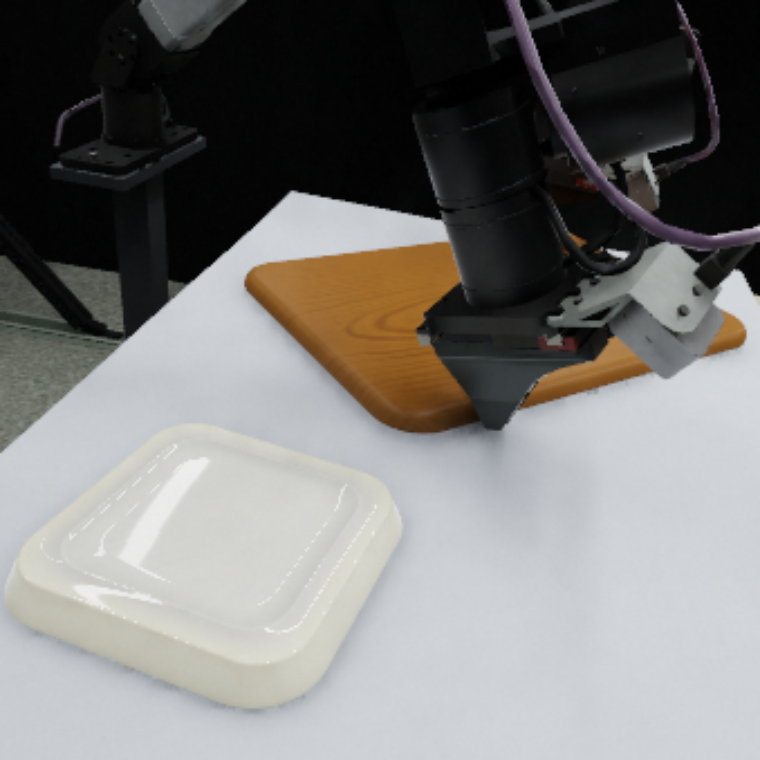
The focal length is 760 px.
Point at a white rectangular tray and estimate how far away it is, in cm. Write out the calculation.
Pixel: (270, 548)
Edge pixels: (73, 502), (357, 614)
Size in pixels = √((357 - 73)² + (614 - 502)²) = 305 px
True size ≈ 14.5 cm
Depth = focal length × true size / size in pixels = 760 × 14.5 / 305 = 36.1 cm
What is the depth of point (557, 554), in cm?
40.3
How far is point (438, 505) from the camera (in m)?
0.425
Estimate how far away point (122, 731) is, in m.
0.288
